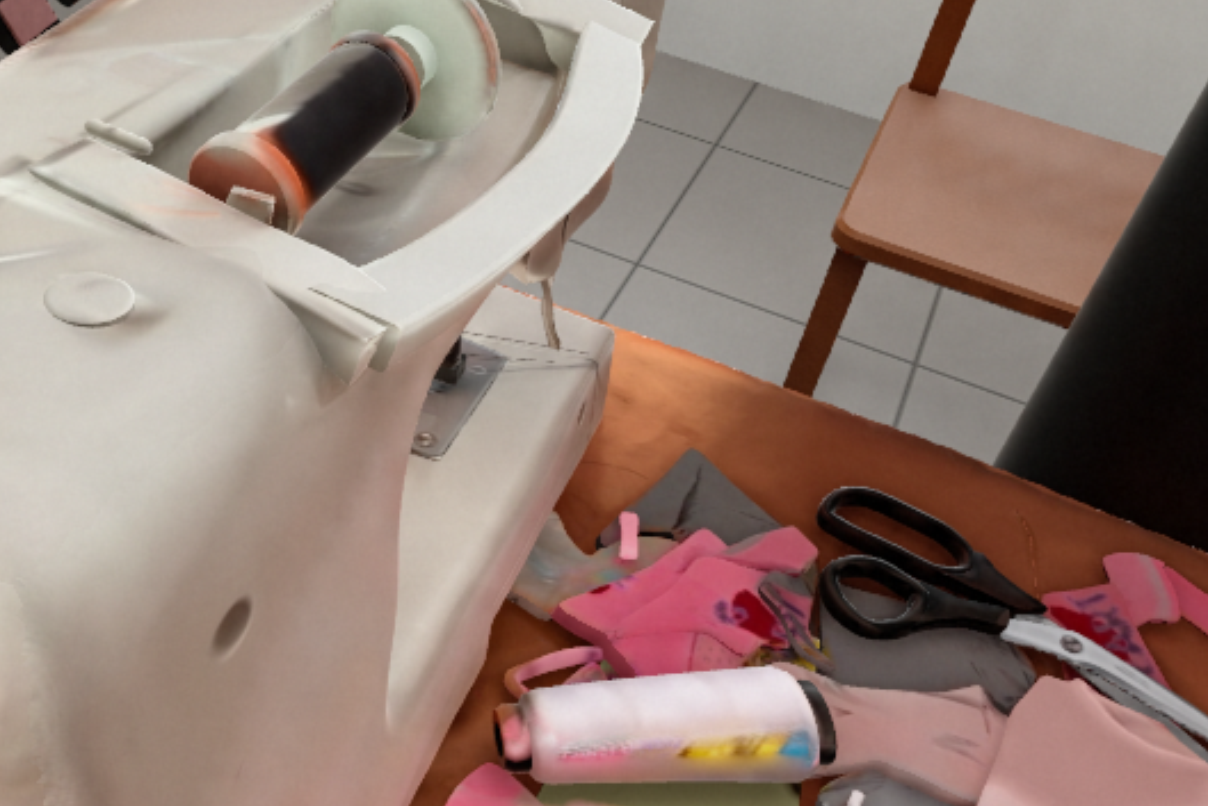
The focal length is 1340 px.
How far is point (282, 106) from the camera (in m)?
0.266
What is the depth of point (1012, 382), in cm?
202.9
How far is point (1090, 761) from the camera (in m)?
0.502
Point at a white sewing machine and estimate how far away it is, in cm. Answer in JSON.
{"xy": [53, 718], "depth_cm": 20.4}
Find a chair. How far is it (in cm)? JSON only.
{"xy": [923, 218], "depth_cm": 147.8}
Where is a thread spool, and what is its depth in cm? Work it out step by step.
Pixel: (316, 106)
Opposite edges: (275, 95), (350, 171)
Span in pixels = sqrt((350 - 275)^2 + (171 - 95)^2) = 107 px
Real span ≈ 2.1 cm
Distance from the camera = focal length * real span / span in pixels = 1340 * 2.1 / 107 = 26.3 cm
